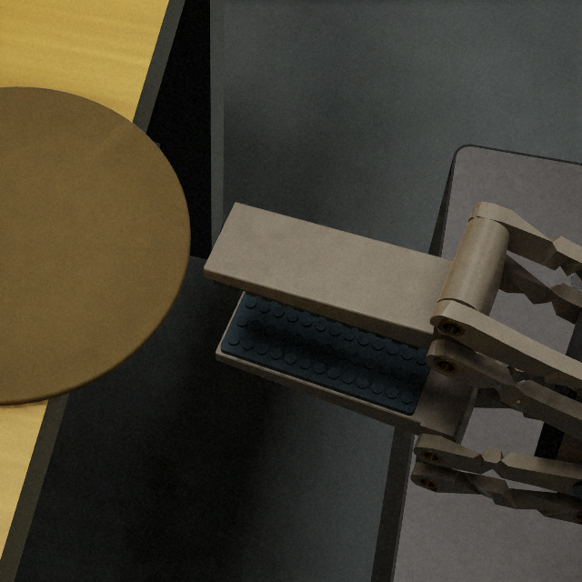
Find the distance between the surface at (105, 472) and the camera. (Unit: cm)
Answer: about 117.2 centimetres
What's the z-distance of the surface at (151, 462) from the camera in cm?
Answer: about 117.7 centimetres
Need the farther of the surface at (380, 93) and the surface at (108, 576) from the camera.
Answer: the surface at (380, 93)
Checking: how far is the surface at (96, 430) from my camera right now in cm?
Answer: about 118.8 centimetres
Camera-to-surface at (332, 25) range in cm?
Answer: about 138.8 centimetres
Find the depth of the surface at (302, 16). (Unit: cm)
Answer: about 139.1 centimetres
